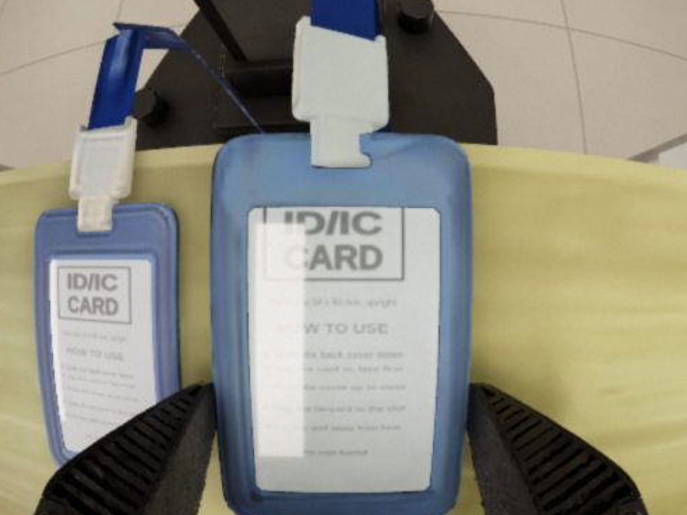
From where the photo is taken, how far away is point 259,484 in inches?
4.12

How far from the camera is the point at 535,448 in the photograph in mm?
80

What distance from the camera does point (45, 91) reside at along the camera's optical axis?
0.943 metres

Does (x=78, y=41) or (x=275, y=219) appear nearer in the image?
(x=275, y=219)

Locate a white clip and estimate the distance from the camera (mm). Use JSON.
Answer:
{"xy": [340, 74], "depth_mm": 104}

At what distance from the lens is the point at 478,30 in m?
0.870

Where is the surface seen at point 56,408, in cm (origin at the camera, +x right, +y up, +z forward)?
(-11.6, -6.0, 13.4)

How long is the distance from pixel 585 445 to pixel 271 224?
3.71 inches

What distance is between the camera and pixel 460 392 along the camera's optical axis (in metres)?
0.105

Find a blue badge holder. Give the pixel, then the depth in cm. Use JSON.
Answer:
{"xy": [373, 436], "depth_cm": 10.5}

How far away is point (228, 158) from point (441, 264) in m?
0.062

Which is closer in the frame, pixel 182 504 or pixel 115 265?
pixel 182 504

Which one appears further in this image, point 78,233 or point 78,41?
point 78,41

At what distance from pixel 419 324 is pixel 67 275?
0.420ft

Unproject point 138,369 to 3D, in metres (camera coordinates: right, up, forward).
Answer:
(-0.072, -0.039, 0.133)

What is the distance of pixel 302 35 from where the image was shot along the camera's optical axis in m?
0.100

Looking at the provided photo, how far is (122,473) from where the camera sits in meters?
0.071

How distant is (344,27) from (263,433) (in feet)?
0.375

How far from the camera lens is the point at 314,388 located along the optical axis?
105 mm
